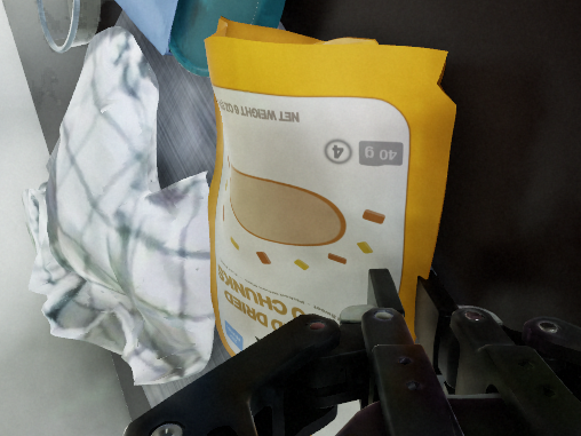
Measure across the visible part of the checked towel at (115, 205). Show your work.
True span ~ 23.4 cm
Opposite edges: (107, 27), (122, 359)
Span in the image = sqrt((122 - 107)**2 + (359 - 27)**2) = 332 px
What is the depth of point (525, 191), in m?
0.162
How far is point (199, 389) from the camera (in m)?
0.089
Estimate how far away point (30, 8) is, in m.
0.453
